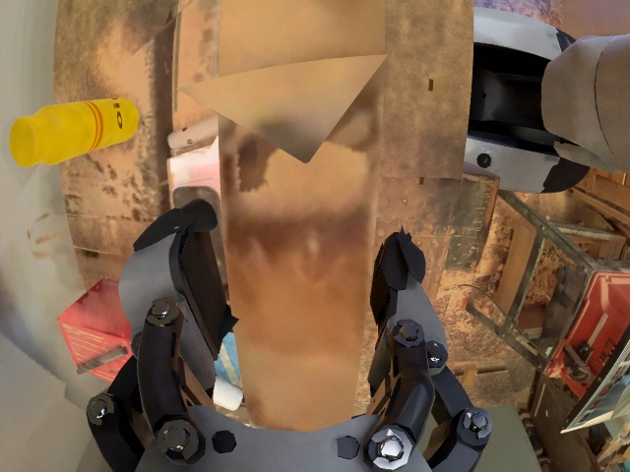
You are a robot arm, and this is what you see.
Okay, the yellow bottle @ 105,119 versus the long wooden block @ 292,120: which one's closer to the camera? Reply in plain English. In the depth comparison of the yellow bottle @ 105,119 and the long wooden block @ 292,120, the closer one is the long wooden block.
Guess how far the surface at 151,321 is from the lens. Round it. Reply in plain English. In camera coordinates, the surface at 151,321 has a depth of 0.07 m.
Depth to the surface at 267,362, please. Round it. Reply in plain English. In camera coordinates, the surface at 267,362 has a depth of 0.13 m.
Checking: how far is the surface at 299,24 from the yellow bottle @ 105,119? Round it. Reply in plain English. The vector from the surface at 299,24 to the yellow bottle @ 105,119 has a length of 0.36 m.
